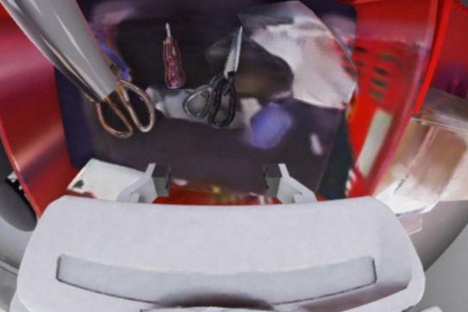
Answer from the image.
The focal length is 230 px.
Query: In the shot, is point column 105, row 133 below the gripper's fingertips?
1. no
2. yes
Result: 1. no
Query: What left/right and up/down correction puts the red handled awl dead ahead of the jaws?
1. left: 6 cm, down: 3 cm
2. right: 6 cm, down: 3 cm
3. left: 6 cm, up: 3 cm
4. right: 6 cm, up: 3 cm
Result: 3. left: 6 cm, up: 3 cm
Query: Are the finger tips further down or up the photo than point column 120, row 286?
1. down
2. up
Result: 2. up
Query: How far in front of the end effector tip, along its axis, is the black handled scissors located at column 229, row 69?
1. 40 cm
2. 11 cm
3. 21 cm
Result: 3. 21 cm
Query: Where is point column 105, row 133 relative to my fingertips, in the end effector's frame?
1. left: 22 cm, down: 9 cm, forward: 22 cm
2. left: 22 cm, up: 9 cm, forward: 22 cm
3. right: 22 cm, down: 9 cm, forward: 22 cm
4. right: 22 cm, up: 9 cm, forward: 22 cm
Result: 1. left: 22 cm, down: 9 cm, forward: 22 cm
